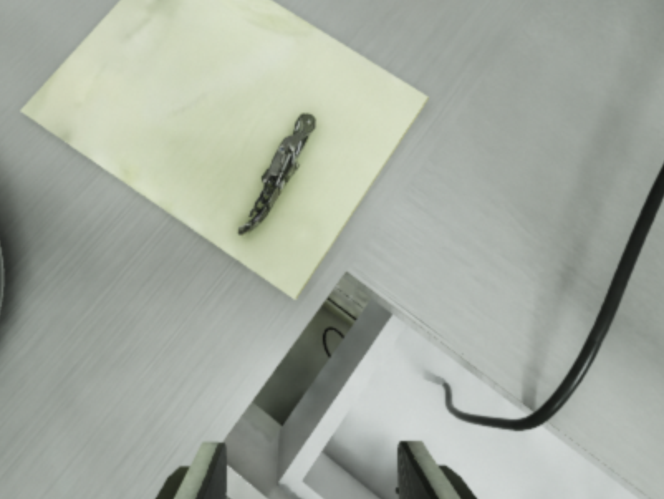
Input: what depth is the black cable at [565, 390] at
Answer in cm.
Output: 26.7 cm
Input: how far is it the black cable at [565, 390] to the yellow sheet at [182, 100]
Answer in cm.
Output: 36.3 cm
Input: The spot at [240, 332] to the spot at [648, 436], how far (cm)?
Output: 31.8 cm
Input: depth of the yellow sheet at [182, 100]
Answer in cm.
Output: 28.3 cm
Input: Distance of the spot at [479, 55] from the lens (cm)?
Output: 32.8 cm
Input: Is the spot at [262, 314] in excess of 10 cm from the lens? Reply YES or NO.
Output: YES
